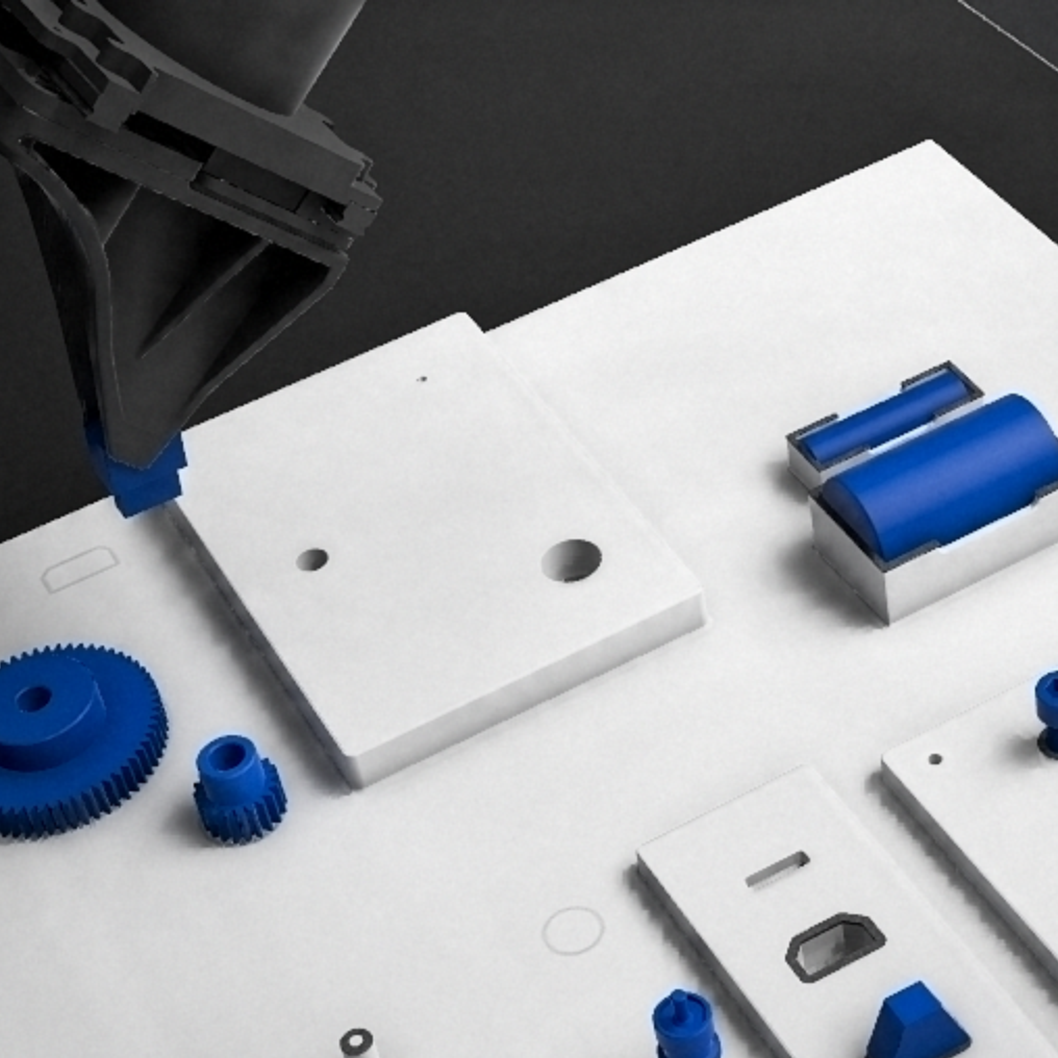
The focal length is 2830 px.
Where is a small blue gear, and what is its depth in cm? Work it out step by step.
Location: (255, 796)
Endpoints: (220, 737), (252, 834)
Size in pixels = √((252 − 220)² + (834 − 737)²) = 102 px
True size ≈ 2.6 cm
Distance from the camera = focal length × true size ÷ size in pixels = 2830 × 2.6 ÷ 102 = 72.1 cm
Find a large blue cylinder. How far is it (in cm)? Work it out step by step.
Location: (1009, 438)
Endpoints: (852, 528), (1053, 434)
Size in pixels = √((1053 − 852)² + (528 − 434)²) = 222 px
True size ≈ 6.0 cm
Distance from the camera = focal length × true size ÷ size in pixels = 2830 × 6.0 ÷ 222 = 76.5 cm
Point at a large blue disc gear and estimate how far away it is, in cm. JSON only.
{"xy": [55, 729], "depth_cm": 73.3}
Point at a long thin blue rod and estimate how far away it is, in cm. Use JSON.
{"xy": [911, 407], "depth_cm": 79.2}
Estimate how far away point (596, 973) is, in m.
0.678
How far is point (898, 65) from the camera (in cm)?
95.2
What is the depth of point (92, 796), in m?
0.731
